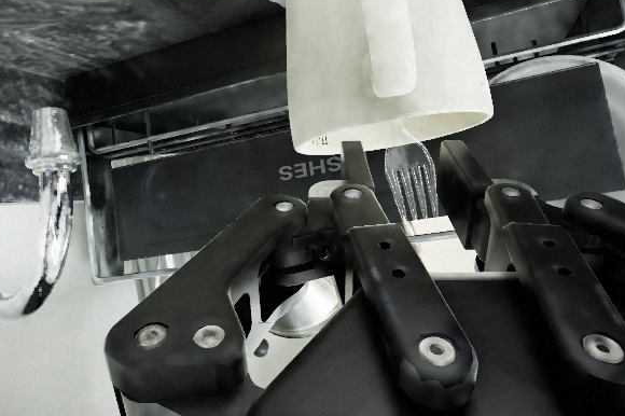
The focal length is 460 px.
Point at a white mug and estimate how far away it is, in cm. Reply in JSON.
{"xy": [367, 56], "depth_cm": 18.0}
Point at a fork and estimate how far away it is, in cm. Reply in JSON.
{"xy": [405, 146], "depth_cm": 25.9}
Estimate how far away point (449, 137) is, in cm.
27.4
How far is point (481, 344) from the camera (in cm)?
7.9
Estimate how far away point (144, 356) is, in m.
0.075
